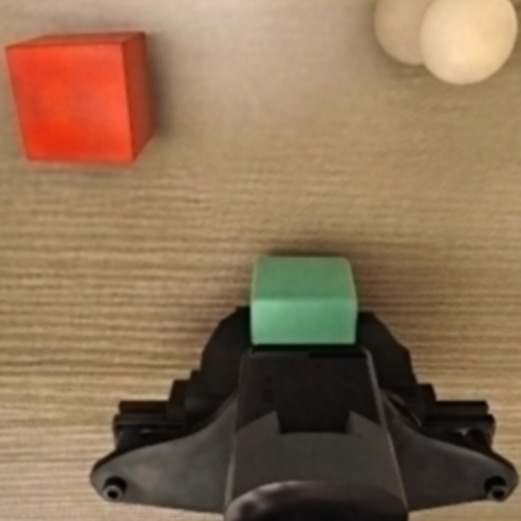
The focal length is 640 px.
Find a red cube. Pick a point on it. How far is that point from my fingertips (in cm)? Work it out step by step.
Where the fingertips would meet: pixel (300, 341), depth ≈ 21.0 cm
Red cube: pixel (72, 75), depth ≈ 15.8 cm
Ahead = object depth − fingertip depth = 15.8 − 21.0 = -5.2 cm
Right of the fingertips ≈ -5.8 cm
Down from the fingertips ≈ -6.9 cm
Distance = √(ahead² + right² + down²) = √((-5.2)² + (-5.8)² + (-6.9)²) = 10.4 cm
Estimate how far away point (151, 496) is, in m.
0.154
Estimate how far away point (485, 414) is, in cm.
16.8
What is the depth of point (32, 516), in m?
0.267
